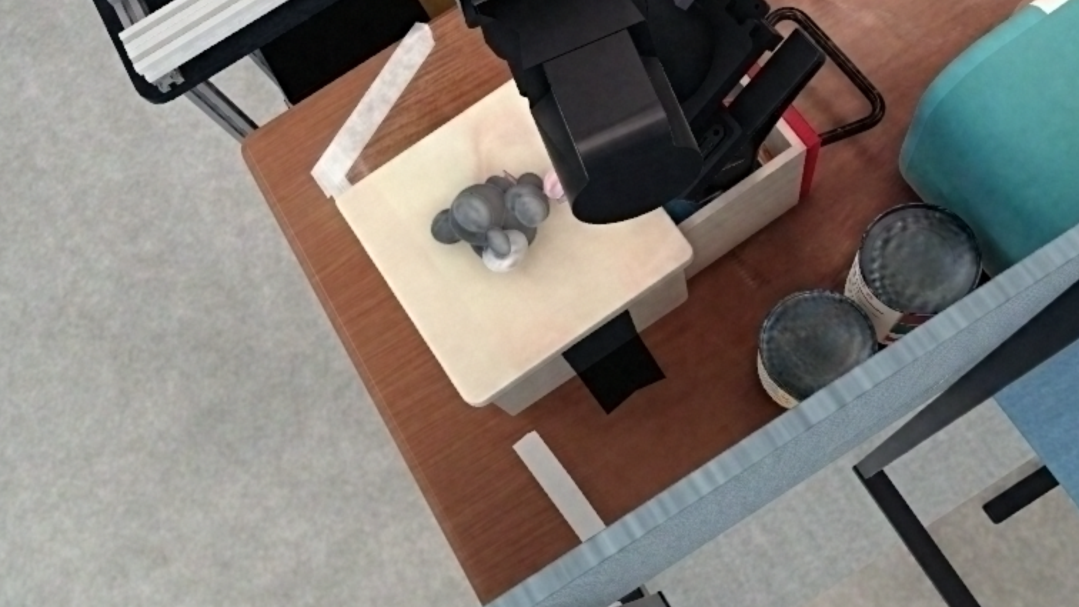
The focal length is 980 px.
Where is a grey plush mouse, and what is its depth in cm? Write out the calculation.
Pixel: (478, 207)
Endpoints: (469, 185), (536, 235)
Span in pixels = √((536 - 469)² + (235 - 185)²) = 84 px
Actual span ≈ 4.5 cm
Depth = focal length · actual span / span in pixels = 980 · 4.5 / 84 = 52.5 cm
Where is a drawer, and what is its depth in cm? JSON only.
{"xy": [710, 236], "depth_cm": 58.0}
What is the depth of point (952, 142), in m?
0.51
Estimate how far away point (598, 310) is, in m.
0.53
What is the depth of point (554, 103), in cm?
38.8
